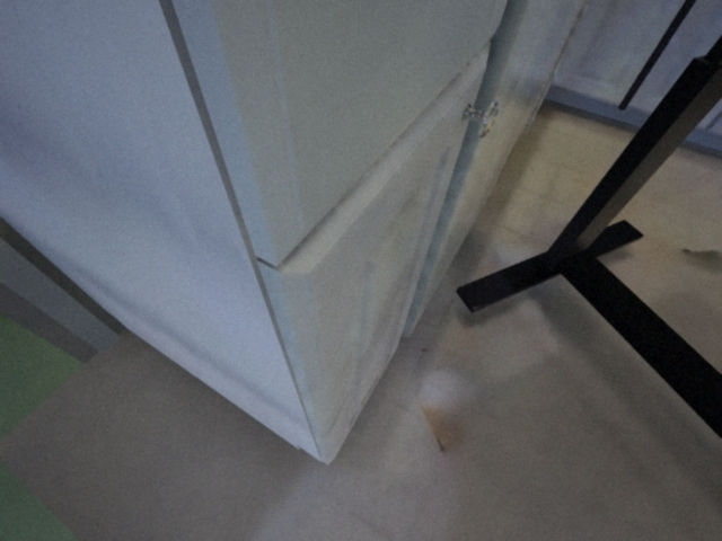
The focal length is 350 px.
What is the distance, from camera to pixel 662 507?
2.286ft

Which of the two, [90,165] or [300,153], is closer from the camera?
[300,153]

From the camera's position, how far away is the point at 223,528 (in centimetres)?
64.8

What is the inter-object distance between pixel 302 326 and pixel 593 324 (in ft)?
3.291

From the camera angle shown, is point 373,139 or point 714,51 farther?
point 714,51

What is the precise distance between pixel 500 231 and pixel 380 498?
2.730 ft

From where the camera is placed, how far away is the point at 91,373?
80.3cm

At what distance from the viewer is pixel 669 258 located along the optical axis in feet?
3.565

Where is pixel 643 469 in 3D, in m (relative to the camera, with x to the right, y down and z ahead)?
(0.598, 0.421, 0.736)

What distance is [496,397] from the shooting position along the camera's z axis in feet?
2.662

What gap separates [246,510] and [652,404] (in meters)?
0.929

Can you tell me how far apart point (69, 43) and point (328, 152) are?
0.081m

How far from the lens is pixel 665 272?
105.4cm

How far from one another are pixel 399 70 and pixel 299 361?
0.565 feet

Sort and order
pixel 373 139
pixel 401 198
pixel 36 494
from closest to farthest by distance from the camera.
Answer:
pixel 373 139, pixel 401 198, pixel 36 494

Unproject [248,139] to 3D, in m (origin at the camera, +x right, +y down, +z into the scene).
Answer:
(-0.030, -0.036, 0.094)

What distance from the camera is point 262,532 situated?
0.646m

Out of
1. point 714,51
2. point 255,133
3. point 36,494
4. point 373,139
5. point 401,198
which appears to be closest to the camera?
point 255,133

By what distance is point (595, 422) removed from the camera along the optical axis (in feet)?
2.586

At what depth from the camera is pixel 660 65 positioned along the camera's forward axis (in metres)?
1.296

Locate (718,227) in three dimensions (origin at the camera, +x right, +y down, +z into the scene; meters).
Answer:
(1.211, -0.147, 1.179)

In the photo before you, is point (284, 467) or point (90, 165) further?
point (284, 467)

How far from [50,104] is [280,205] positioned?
10.9 cm
